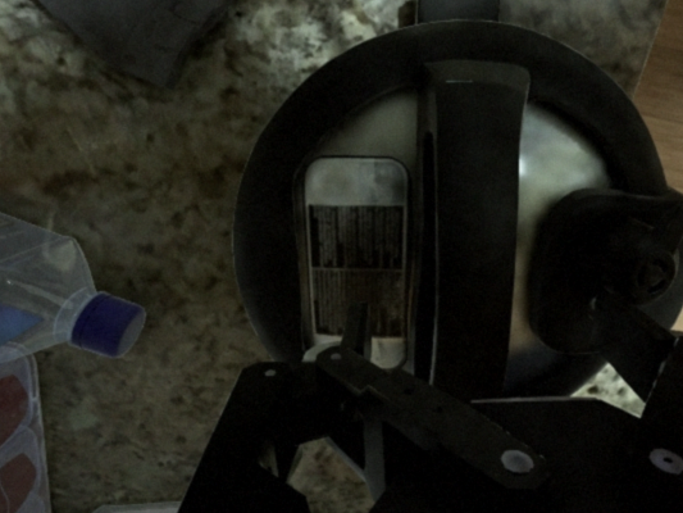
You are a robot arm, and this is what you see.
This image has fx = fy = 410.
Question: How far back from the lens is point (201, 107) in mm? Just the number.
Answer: 229

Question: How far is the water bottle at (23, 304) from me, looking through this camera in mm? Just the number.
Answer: 215

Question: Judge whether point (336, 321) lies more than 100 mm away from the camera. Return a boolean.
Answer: true

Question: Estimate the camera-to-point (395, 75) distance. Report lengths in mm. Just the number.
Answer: 169

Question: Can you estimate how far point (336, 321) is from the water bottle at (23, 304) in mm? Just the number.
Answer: 151

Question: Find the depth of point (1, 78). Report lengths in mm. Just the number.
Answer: 235

